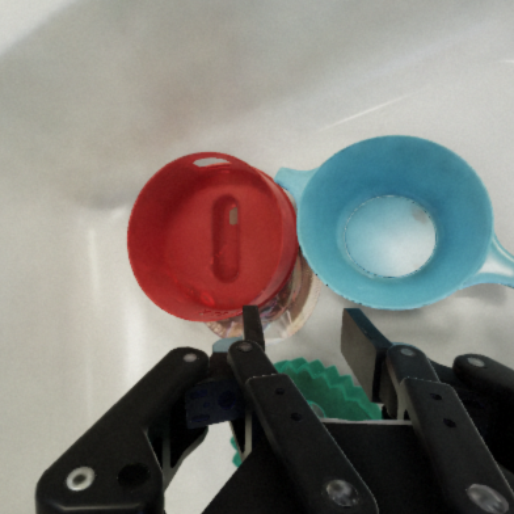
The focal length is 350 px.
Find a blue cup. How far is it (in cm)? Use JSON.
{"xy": [355, 240], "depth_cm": 25.5}
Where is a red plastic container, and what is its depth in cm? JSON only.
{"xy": [177, 214], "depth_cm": 31.3}
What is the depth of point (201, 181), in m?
0.307
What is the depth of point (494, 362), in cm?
10.9
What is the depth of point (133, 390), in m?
0.094
